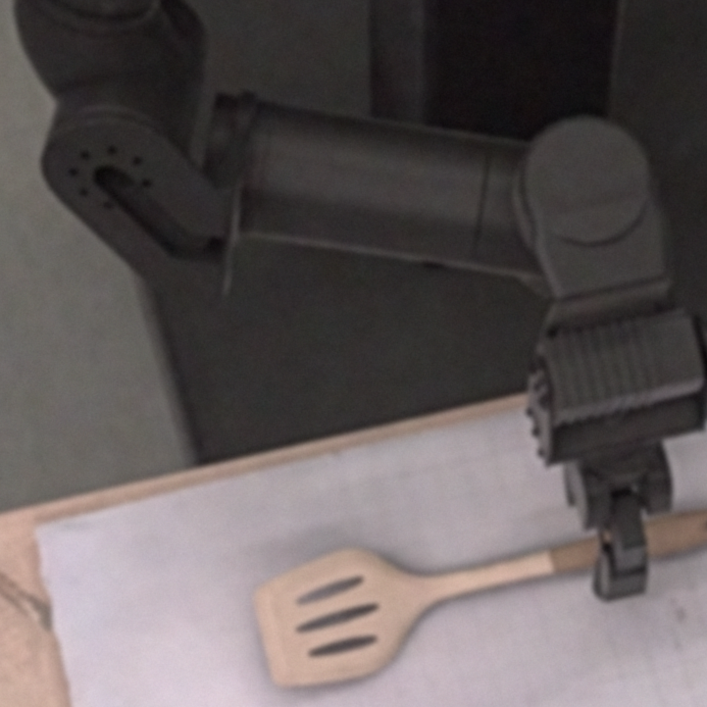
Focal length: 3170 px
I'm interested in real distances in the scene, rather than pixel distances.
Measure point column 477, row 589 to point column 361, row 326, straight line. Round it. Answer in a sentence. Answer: The real-world distance between point column 477, row 589 and point column 361, row 326 is approximately 2 feet.
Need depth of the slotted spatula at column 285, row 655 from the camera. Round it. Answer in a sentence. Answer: From the viewpoint of this photo, the slotted spatula at column 285, row 655 is 6 feet away.
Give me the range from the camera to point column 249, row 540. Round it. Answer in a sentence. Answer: Point column 249, row 540 has a depth from the camera of 7 feet.
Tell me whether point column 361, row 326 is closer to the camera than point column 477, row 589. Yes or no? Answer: no
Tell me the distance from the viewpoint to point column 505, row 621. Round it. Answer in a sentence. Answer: The estimated depth of point column 505, row 621 from the camera is 7 feet.
